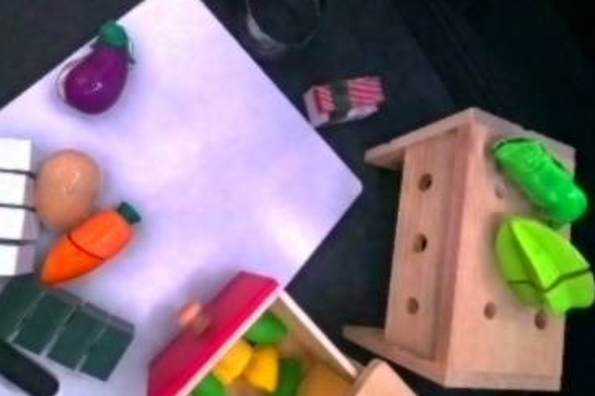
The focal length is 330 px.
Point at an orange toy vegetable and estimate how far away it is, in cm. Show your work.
Location: (111, 237)
Endpoints: (87, 250), (130, 207)
Size in pixels = √((130 - 87)² + (250 - 207)²) = 61 px
True size ≈ 4.5 cm
Depth = focal length · true size / size in pixels = 330 · 4.5 / 61 = 24.3 cm
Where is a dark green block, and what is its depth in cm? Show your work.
Location: (77, 349)
Endpoints: (65, 326), (92, 345)
Size in pixels = √((92 - 65)² + (345 - 326)²) = 33 px
True size ≈ 2.3 cm
Depth = focal length · true size / size in pixels = 330 · 2.3 / 33 = 23.0 cm
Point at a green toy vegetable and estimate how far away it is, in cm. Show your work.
Location: (533, 175)
Endpoints: (513, 141), (575, 219)
Size in pixels = √((575 - 513)² + (219 - 141)²) = 100 px
True size ≈ 7.6 cm
Depth = focal length · true size / size in pixels = 330 · 7.6 / 100 = 25.1 cm
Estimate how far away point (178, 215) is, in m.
0.294
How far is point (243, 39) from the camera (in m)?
0.327
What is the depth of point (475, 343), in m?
0.241
